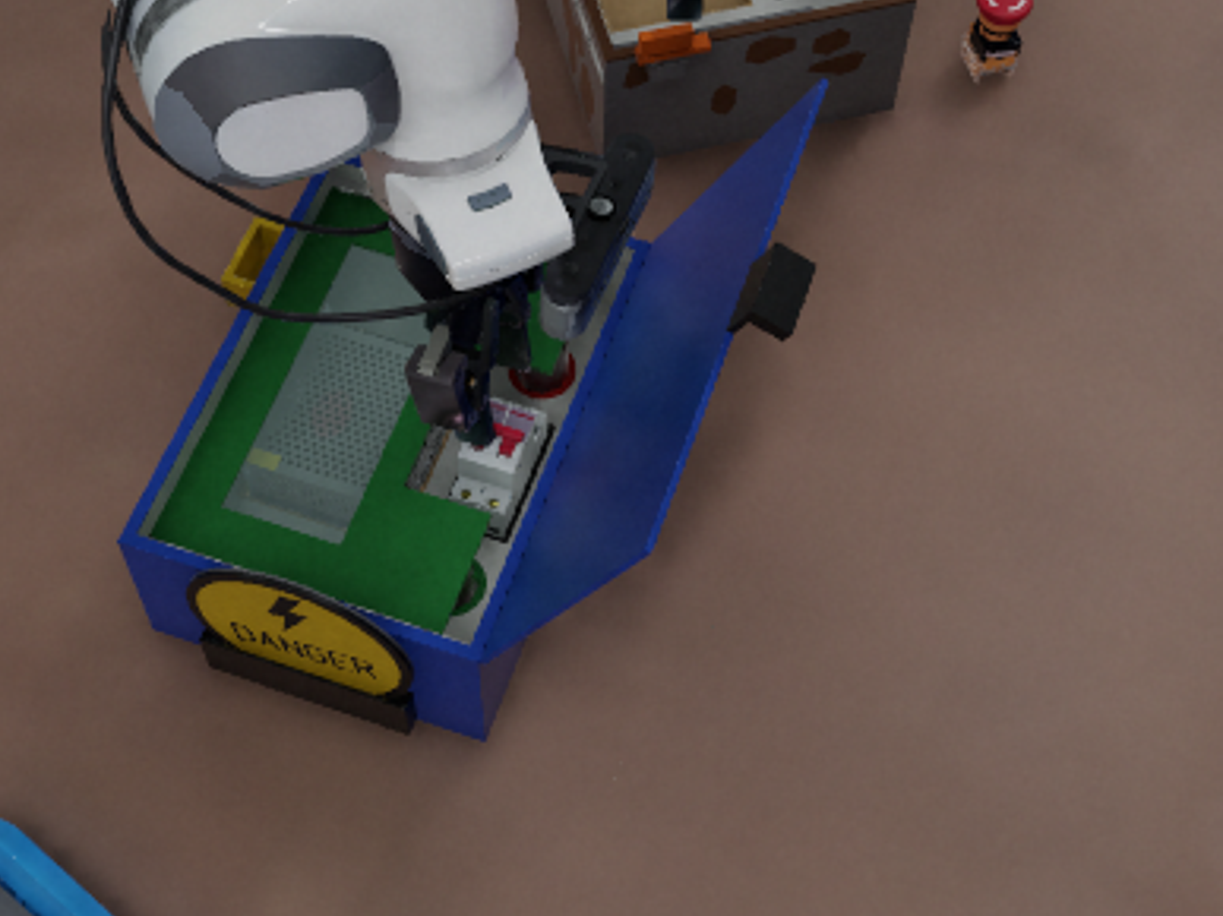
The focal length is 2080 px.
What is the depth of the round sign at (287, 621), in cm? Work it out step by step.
True size: about 13.8 cm
Endpoints: (186, 587), (413, 665)
Size in the image = sqrt((413 - 186)^2 + (665 - 587)^2) = 240 px
Depth = focal length * true size / size in the image = 2080 * 13.8 / 240 = 119.6 cm
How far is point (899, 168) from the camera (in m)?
1.49
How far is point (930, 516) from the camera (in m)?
1.34
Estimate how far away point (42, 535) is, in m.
1.32
